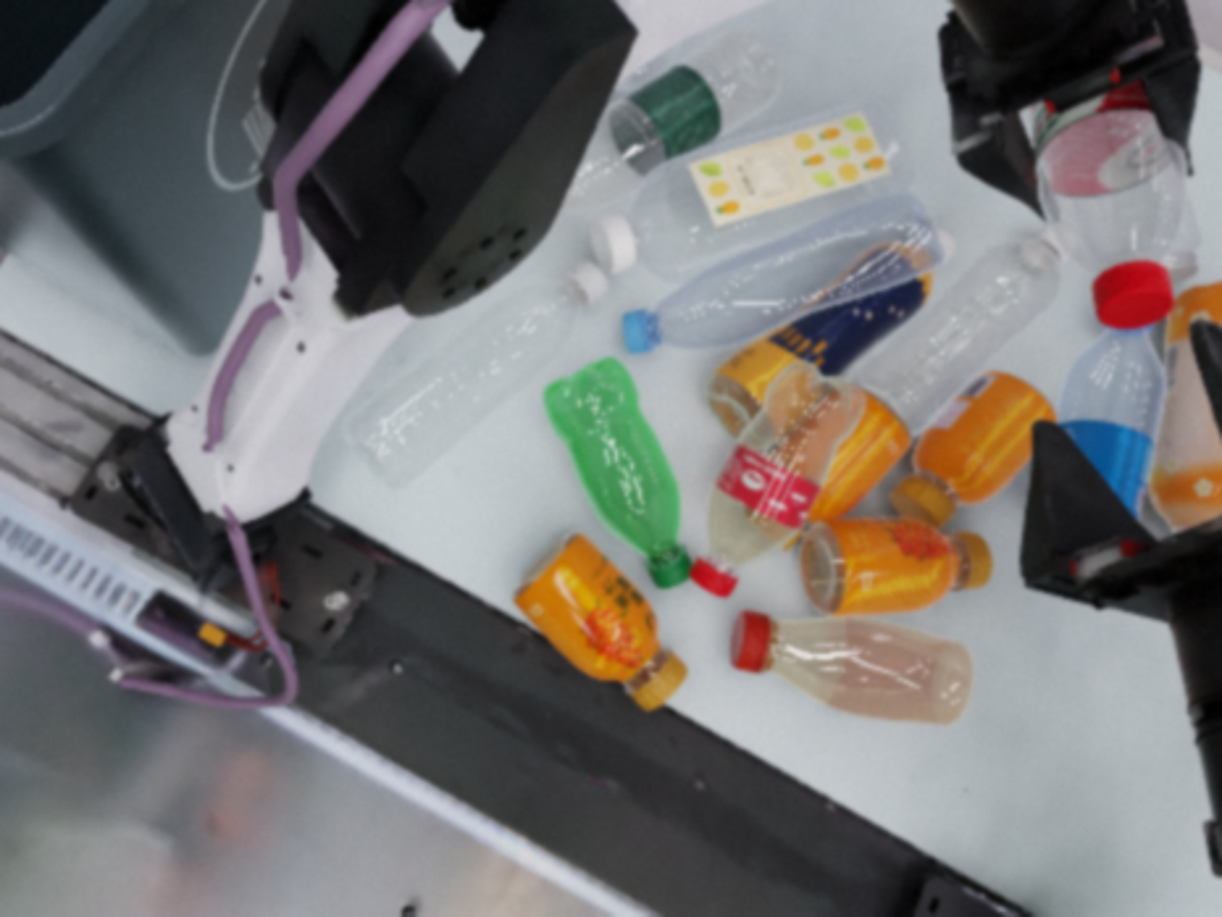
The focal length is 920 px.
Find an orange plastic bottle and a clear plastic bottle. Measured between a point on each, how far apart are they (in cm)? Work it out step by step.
Orange plastic bottle: at (603, 616), depth: about 57.2 cm
Clear plastic bottle: at (844, 261), depth: about 61.0 cm
Difference across the image: about 28.2 cm
Depth difference = 61.0 - 57.2 = 3.8 cm
Straight-line distance = sqrt(difference across the image^2 + depth difference^2) = sqrt(28.2^2 + 3.8^2) = 28.5 cm
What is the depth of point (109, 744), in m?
0.592
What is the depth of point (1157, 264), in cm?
43.4
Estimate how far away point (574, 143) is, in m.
0.274
